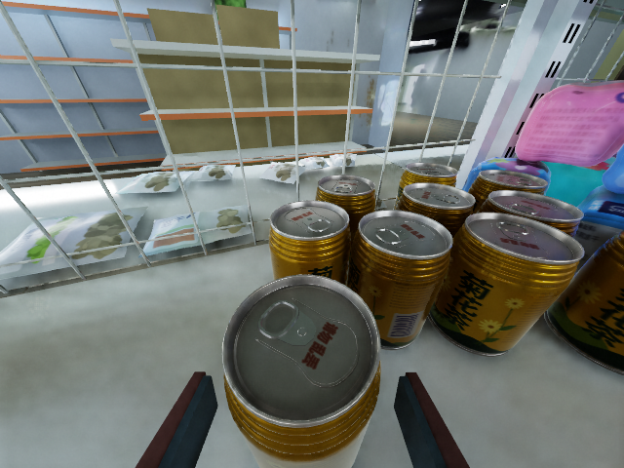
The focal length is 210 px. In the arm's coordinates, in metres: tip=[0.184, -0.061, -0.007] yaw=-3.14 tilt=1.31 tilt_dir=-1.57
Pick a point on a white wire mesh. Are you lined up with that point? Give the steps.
White wire mesh: at (17, 34)
Spot straight below the gripper: (306, 403)
Offset right in the image: about -0.186 m
Offset up in the image: about 0.134 m
Image right, in the arm's axes = (cos(yaw), sin(yaw)) = (cos(-3.14), sin(-3.14)) = (-1.000, -0.002)
Image up, in the arm's axes = (-sin(yaw), cos(yaw)) = (0.002, -1.000)
Move = offset right * image right + offset up * image up = -0.186 * (-1.000, -0.002) + 0.134 * (0.002, -1.000) = (0.186, -0.134) m
Target = tip + move = (0.184, -0.061) + (0.186, -0.134) = (0.370, -0.195) m
Distance to move = sqrt(0.186^2 + (-0.134)^2) = 0.229 m
Lined up (within 0.02 m)? 0.229 >= 0.02, so no
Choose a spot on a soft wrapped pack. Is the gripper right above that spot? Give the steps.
Soft wrapped pack: at (581, 131)
Spot straight below the gripper: (306, 403)
Offset right in the image: about 0.301 m
Offset up in the image: about 0.212 m
Image right, in the arm's axes = (cos(yaw), sin(yaw)) = (cos(-3.14), sin(-3.14)) = (-1.000, -0.002)
Image up, in the arm's axes = (-sin(yaw), cos(yaw)) = (0.002, -1.000)
Move = offset right * image right + offset up * image up = 0.301 * (-1.000, -0.002) + 0.212 * (0.002, -1.000) = (-0.301, -0.213) m
Target = tip + move = (0.184, -0.061) + (-0.301, -0.213) = (-0.117, -0.274) m
Distance to move = sqrt((-0.301)^2 + (-0.213)^2) = 0.369 m
Lined up (within 0.02 m)? 0.369 >= 0.02, so no
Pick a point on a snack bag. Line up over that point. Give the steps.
Snack bag: at (287, 175)
Spot straight below the gripper: (306, 403)
Offset right in the image: about -0.046 m
Offset up in the image: about 0.367 m
Image right, in the arm's axes = (cos(yaw), sin(yaw)) = (cos(-3.14), sin(-3.14)) = (-1.000, -0.002)
Image up, in the arm's axes = (-sin(yaw), cos(yaw)) = (0.002, -1.000)
Move = offset right * image right + offset up * image up = -0.046 * (-1.000, -0.002) + 0.367 * (0.002, -1.000) = (0.047, -0.367) m
Target = tip + move = (0.184, -0.061) + (0.047, -0.367) = (0.231, -0.428) m
Distance to move = sqrt(0.047^2 + (-0.367)^2) = 0.370 m
Already lined up (within 0.02 m)? 0.370 >= 0.02, so no
